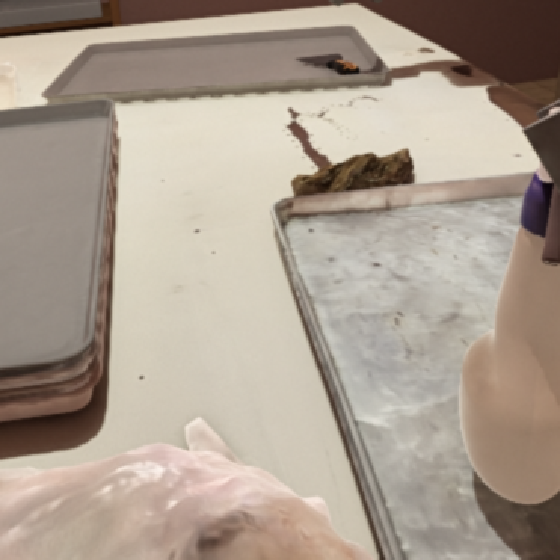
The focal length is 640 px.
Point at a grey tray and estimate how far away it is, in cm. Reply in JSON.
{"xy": [210, 76], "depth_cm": 132.5}
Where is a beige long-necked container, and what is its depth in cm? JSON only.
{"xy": [541, 369], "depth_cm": 33.8}
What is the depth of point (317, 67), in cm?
132.0
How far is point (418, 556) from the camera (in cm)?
35.9
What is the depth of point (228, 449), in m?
0.427
